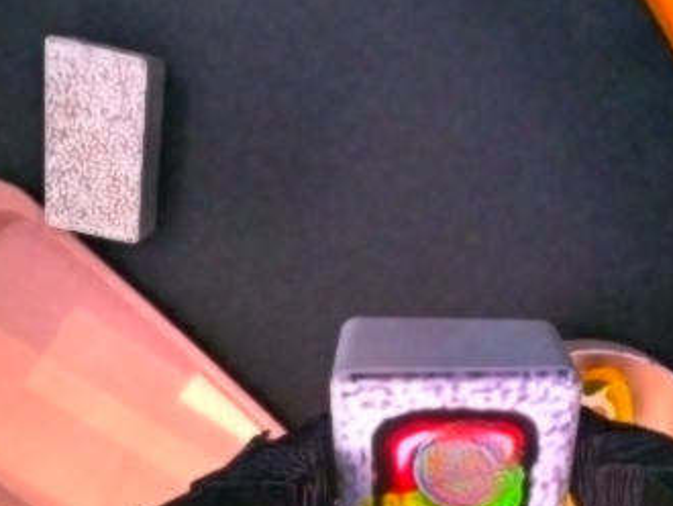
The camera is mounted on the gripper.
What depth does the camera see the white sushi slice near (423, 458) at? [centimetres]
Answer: 9 centimeters
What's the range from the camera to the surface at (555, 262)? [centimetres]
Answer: 27 centimeters
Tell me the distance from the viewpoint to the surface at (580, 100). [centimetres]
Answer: 25 centimeters
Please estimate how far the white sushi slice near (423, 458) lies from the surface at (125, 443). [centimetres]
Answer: 26 centimeters
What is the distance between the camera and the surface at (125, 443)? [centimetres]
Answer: 31 centimeters
